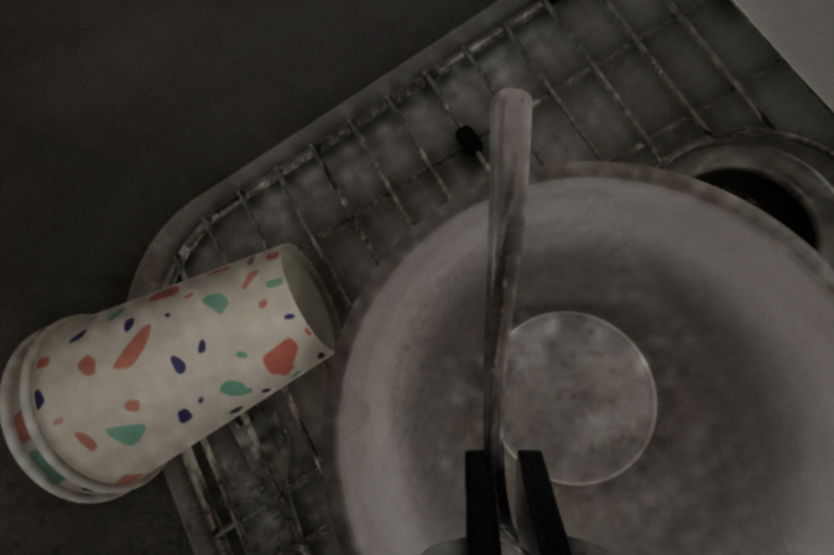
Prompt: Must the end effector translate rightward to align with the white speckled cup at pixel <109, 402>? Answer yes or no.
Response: No.

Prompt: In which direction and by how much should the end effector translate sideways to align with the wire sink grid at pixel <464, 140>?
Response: Left: 4 mm.

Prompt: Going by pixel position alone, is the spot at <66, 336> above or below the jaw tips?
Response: Above.

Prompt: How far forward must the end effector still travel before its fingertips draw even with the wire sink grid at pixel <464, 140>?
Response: 157 mm.

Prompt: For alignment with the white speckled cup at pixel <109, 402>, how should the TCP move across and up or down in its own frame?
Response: Left: 152 mm, down: 14 mm.

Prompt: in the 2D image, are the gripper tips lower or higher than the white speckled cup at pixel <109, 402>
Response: Lower.

